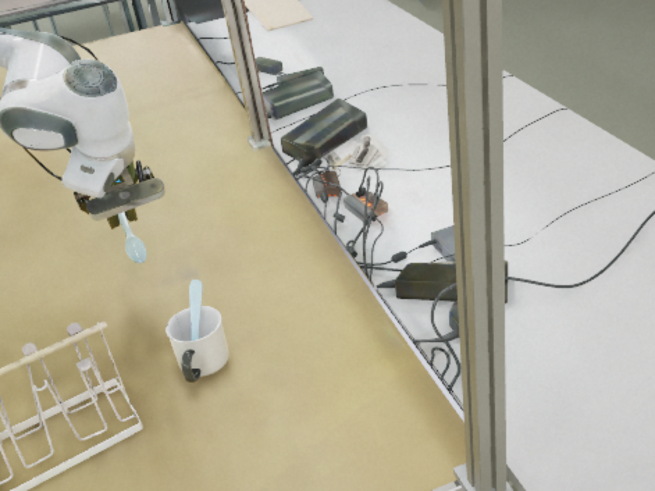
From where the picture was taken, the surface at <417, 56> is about 2.46 m away.
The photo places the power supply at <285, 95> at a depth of 2.22 m.
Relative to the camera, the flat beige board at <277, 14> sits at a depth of 2.96 m.
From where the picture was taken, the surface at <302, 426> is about 1.22 m away.
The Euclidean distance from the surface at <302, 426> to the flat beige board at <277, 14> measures 2.10 m.
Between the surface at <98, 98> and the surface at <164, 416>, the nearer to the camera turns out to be the surface at <98, 98>.
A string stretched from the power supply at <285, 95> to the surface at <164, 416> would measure 1.19 m.
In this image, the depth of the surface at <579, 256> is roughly 1.50 m.
